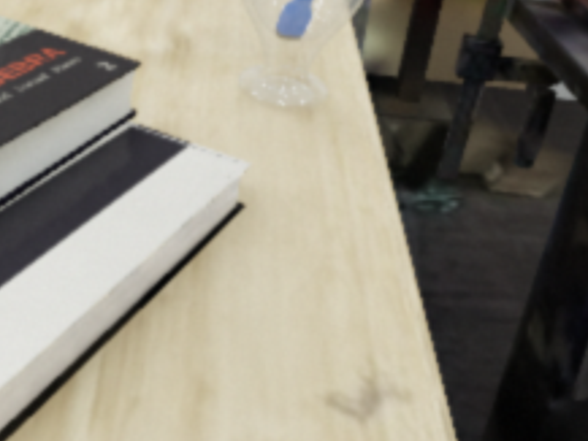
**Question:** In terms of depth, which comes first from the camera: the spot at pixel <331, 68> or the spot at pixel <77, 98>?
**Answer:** the spot at pixel <77, 98>

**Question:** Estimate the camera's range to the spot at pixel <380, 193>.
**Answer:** 21.1 in

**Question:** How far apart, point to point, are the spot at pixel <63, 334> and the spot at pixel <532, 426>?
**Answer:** 23.3 in

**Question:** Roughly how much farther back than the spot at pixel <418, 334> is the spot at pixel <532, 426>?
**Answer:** 16.3 in

